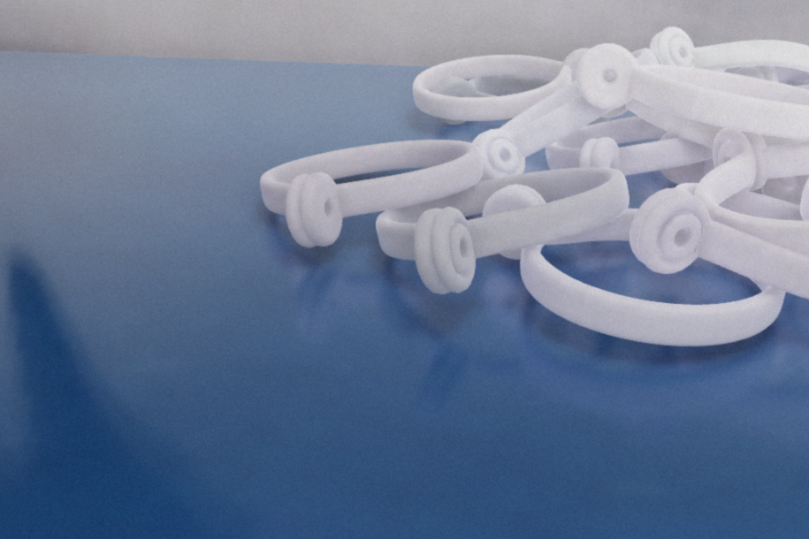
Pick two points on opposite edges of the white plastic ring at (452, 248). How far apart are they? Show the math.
True size ≈ 3.9 cm
Edges: (399, 258), (627, 188)
Size in pixels = √((627 - 399)² + (258 - 188)²) = 239 px
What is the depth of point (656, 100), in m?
0.174
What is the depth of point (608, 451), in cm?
11.0
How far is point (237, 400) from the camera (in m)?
0.117
